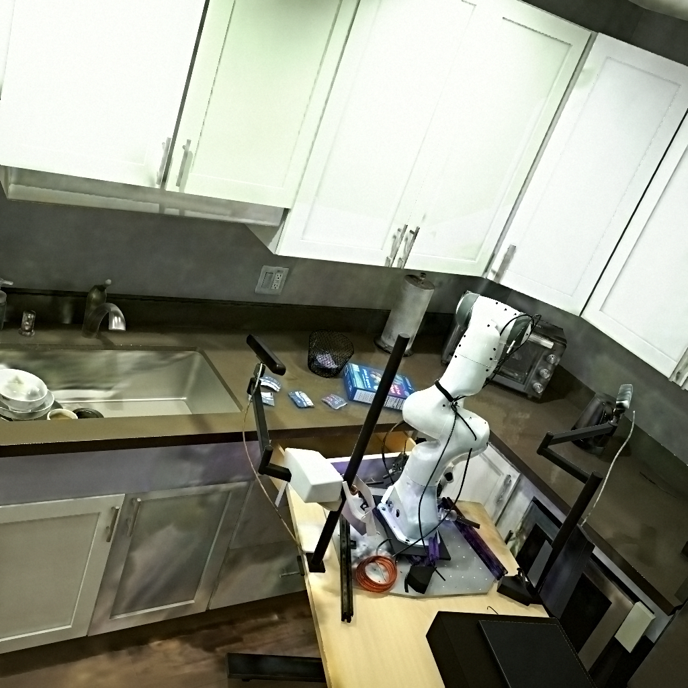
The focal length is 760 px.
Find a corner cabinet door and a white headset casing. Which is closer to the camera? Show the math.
Corner cabinet door: at (609, 162), depth: about 267.2 cm
White headset casing: at (302, 467), depth: about 185.3 cm
Compare the depths: 185.3 < 267.2
Closer to the camera: white headset casing
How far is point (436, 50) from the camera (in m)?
2.278
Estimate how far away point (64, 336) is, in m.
2.394
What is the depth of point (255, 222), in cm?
231.1
